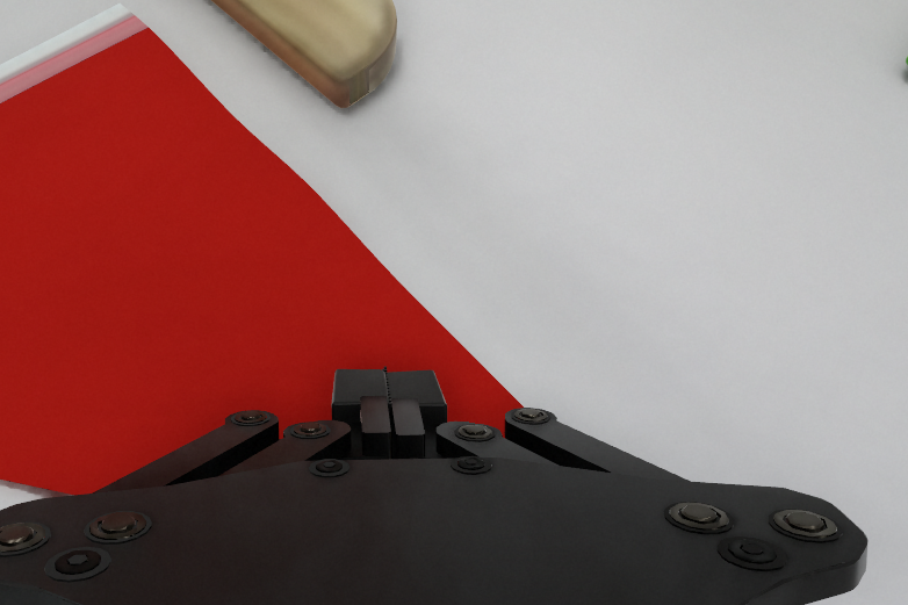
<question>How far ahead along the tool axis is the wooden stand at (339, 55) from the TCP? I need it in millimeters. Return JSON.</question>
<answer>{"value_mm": 50}</answer>
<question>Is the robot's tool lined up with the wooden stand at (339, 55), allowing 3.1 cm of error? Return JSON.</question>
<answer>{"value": false}</answer>
